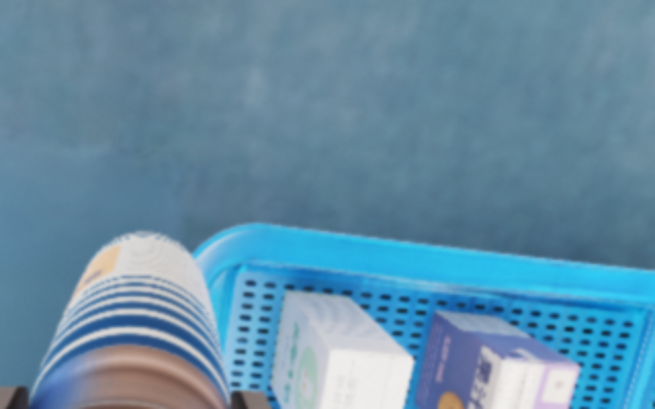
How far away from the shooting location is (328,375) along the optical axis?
333 mm

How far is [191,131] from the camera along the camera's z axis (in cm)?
40.9

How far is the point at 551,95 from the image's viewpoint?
0.46 meters

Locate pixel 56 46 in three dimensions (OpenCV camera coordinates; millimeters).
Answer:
(-154, -92, 382)

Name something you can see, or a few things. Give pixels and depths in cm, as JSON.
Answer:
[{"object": "white milk carton", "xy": [326, 391], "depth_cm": 33.4}]

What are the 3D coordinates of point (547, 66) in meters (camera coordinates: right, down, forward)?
(0.120, -0.078, 0.460)

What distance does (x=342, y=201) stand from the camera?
43.9cm

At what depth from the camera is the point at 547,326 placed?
19.14 inches

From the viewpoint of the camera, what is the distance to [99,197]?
39.9 cm

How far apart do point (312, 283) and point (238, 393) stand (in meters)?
0.29

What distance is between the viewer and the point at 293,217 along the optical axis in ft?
1.42

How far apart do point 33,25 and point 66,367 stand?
302mm

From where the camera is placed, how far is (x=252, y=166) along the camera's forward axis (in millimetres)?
422
